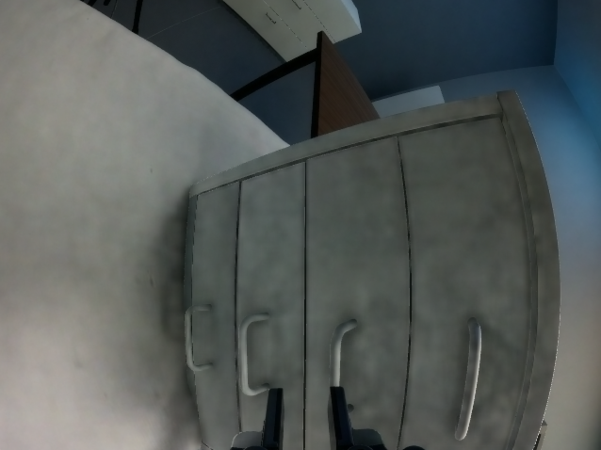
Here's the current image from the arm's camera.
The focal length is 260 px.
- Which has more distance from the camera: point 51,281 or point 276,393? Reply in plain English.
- Point 51,281, I'd say.
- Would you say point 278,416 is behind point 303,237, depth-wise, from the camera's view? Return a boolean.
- false
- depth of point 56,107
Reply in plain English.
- It's about 0.160 m away.
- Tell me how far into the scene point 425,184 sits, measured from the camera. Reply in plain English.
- 0.150 m, roughly.
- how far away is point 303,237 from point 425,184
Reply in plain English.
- Looks like 0.096 m.
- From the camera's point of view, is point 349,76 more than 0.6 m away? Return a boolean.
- true
